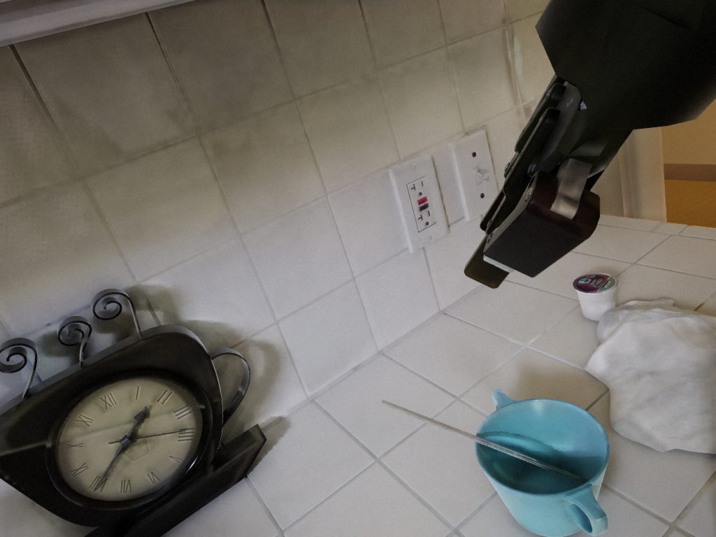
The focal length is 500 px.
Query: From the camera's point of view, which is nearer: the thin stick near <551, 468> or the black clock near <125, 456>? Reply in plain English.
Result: When the thin stick near <551, 468> and the black clock near <125, 456> are compared by distance to the camera, the closer is the thin stick.
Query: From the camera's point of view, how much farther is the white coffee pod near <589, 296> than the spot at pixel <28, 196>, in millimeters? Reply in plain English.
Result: The additional distance from the camera to the white coffee pod near <589, 296>, beyond the spot at pixel <28, 196>, is 152 millimeters.
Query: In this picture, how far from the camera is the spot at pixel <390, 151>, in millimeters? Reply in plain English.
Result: From the viewpoint of this photo, the spot at pixel <390, 151> is 615 millimeters away.
